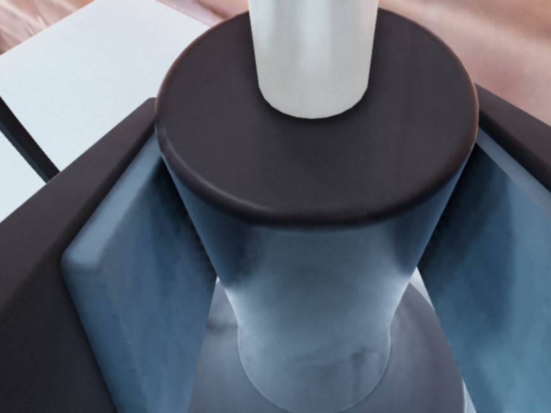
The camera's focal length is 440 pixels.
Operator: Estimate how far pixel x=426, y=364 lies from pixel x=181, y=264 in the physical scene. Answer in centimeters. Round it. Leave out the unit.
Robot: 10
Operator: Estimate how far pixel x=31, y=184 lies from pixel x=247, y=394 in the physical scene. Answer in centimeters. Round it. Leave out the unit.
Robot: 16
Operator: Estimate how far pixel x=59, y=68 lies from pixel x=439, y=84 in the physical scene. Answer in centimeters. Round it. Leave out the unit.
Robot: 27
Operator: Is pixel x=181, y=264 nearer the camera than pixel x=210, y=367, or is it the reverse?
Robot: pixel x=181, y=264
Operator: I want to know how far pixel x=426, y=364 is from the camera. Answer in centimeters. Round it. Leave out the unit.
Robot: 13
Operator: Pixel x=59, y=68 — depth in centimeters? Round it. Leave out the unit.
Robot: 26
